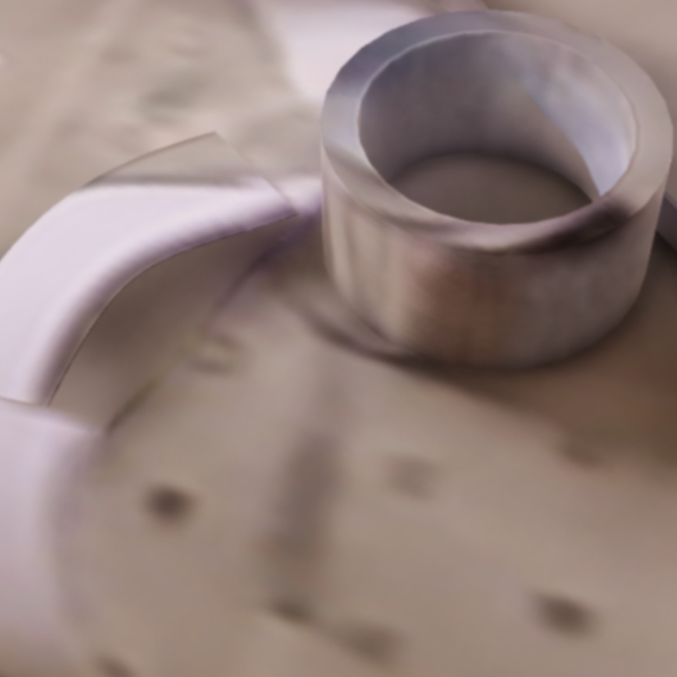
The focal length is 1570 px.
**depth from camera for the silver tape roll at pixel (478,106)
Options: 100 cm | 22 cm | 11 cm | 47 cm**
47 cm

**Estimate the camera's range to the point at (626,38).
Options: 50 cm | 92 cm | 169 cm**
50 cm

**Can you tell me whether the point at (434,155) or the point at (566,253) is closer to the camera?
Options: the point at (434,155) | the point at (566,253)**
the point at (566,253)

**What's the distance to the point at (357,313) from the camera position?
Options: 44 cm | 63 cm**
44 cm

